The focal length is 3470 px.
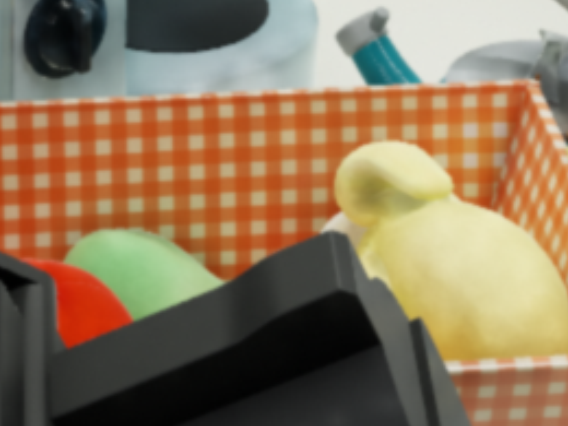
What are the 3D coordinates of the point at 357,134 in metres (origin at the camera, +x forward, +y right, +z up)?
(1.182, 0.025, 0.027)

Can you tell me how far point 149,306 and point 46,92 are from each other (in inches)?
5.16

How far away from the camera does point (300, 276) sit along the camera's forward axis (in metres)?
0.55

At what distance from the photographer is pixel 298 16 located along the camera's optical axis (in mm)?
1349

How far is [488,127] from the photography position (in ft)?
3.90

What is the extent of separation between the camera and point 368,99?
117.9 cm

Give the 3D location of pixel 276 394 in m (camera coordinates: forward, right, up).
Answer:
(0.546, -0.001, -0.029)

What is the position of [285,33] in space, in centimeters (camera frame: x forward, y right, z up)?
(133.6, 0.0, 6.9)

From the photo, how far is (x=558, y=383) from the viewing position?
1037 mm

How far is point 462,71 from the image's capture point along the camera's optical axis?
1238 mm

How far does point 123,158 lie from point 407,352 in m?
0.61

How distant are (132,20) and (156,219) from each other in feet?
0.58

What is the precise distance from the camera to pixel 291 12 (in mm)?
1352

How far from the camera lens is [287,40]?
133.2 cm

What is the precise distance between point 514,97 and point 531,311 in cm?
13.2

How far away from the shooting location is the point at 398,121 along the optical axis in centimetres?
118.3
